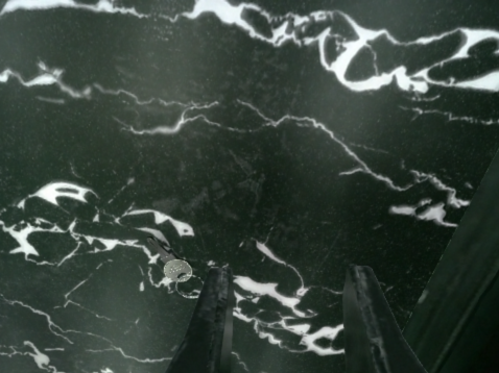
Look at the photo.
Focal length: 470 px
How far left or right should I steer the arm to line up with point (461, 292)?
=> Right 10.5 cm.
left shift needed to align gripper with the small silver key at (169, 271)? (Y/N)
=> Y.
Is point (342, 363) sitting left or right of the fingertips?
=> Right.
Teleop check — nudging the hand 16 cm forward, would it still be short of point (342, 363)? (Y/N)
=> N.
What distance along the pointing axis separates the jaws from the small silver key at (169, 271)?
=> 8.8 cm.
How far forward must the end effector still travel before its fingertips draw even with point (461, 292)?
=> 9.2 cm.
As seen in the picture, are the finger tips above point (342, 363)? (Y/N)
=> Y.
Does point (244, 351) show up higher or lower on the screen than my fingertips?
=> Lower.
